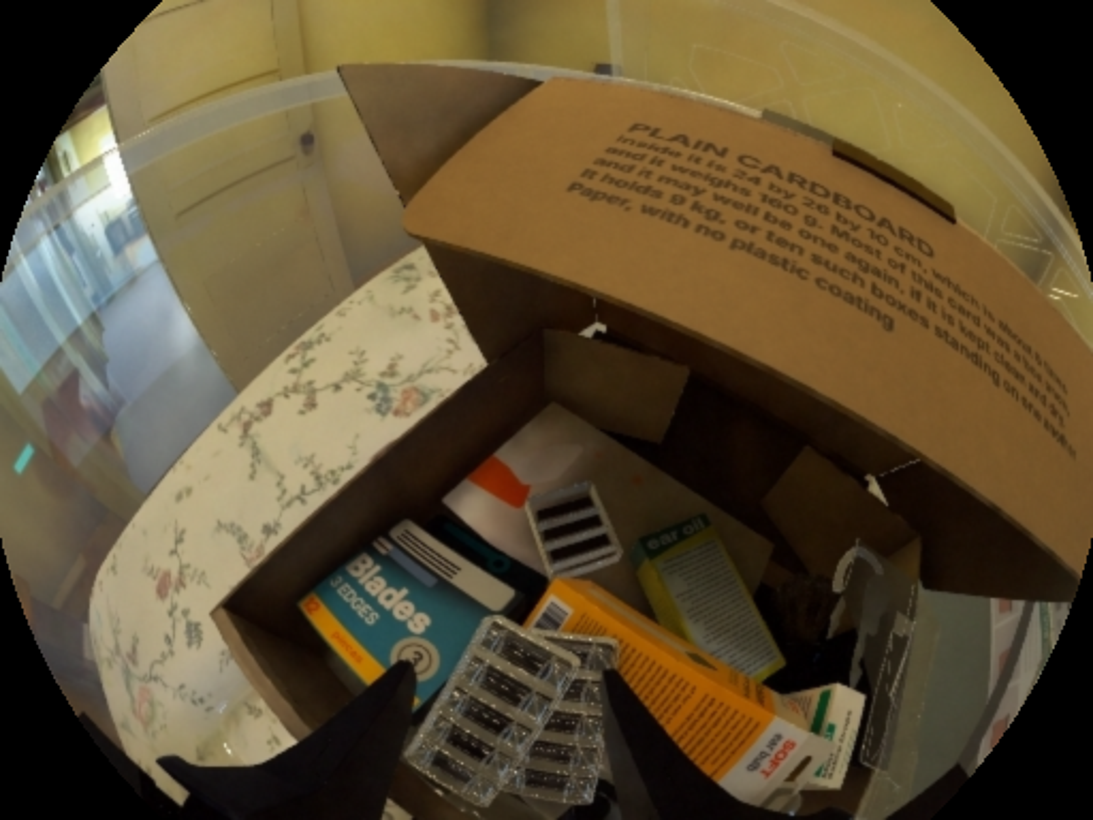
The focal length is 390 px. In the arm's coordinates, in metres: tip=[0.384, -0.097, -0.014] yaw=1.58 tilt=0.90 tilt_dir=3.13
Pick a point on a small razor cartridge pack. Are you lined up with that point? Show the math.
Small razor cartridge pack: at (583, 524)
Going straight down, the gripper lands at: (510, 679)
Error right in the picture: about 0.036 m
Error up in the picture: about 0.087 m
Picture right, in the arm's axes = (cos(yaw), sin(yaw)) = (cos(1.58), sin(1.58)) = (-0.009, 1.000)
Picture up, in the arm's axes = (-sin(yaw), cos(yaw)) = (-1.000, -0.009)
Move = error right * picture right + error up * picture up = 0.036 * (-0.009, 1.000) + 0.087 * (-1.000, -0.009) = (-0.087, 0.035) m
Goal = tip + move = (0.384, -0.097) + (-0.087, 0.035) = (0.297, -0.062) m
Length of the move = sqrt((-0.087)^2 + 0.035^2) = 0.094 m
Lined up (within 0.02 m)? 0.094 >= 0.02, so no
